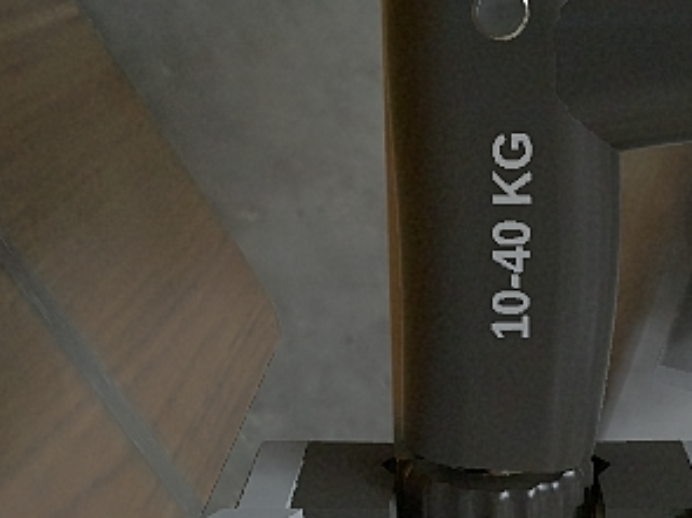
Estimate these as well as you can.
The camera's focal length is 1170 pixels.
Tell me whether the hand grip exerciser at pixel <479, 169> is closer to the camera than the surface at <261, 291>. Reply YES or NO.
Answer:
YES
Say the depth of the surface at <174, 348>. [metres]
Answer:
Looks like 0.571m.
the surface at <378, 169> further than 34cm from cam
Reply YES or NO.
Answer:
YES
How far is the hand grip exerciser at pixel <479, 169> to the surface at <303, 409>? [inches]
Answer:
Best guess: 25.7in.
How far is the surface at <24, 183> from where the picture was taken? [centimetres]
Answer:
Depth: 52.1cm.
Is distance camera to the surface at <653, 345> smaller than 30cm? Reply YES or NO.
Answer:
YES
